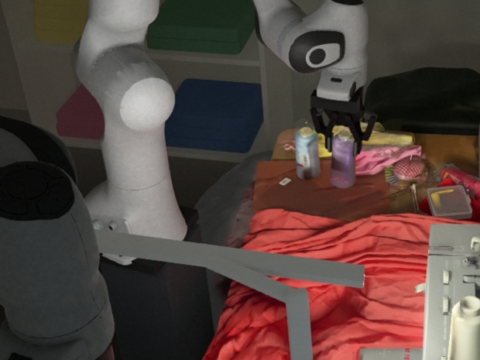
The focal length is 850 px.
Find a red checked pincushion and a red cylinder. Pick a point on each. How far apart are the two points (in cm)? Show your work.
Red checked pincushion: at (417, 171), depth: about 185.9 cm
Red cylinder: at (478, 186), depth: about 176.8 cm
Gap in the image plane: about 11.8 cm
Depth gap = 185.9 - 176.8 = 9.1 cm
Distance = sqrt(gap in the image plane^2 + depth gap^2) = sqrt(11.8^2 + 9.1^2) = 14.9 cm
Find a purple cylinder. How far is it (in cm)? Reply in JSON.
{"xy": [341, 140], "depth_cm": 171.7}
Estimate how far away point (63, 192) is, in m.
0.677
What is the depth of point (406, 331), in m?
1.378
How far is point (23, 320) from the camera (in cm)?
71.0
